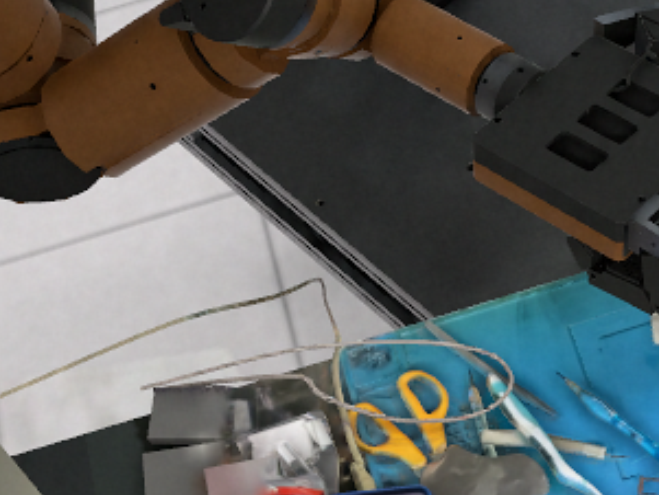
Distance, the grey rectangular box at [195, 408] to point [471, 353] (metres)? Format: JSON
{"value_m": 0.21}

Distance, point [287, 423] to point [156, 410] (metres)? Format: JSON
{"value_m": 0.11}

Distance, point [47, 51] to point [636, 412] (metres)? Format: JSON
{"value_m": 0.50}

